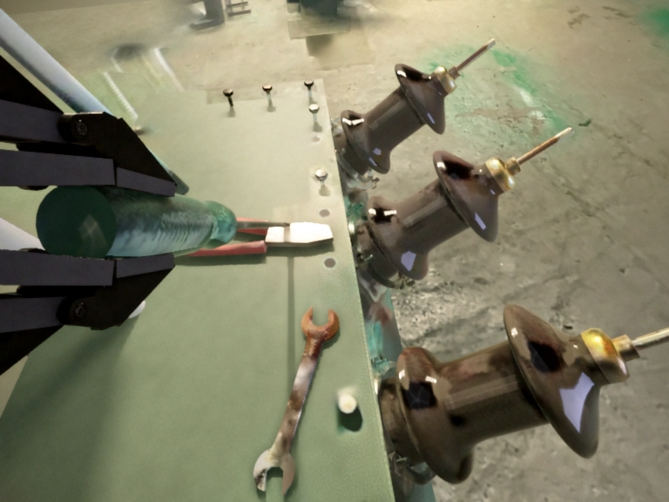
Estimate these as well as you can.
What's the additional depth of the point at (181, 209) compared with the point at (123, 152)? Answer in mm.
40 mm
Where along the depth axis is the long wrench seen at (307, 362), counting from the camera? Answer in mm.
374 mm
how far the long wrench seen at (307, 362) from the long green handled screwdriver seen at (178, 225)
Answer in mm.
256 mm
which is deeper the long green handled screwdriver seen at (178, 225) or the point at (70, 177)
The long green handled screwdriver seen at (178, 225)
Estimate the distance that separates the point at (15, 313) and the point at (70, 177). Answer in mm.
37 mm
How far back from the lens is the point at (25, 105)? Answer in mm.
91 mm
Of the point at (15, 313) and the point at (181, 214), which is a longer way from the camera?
The point at (181, 214)
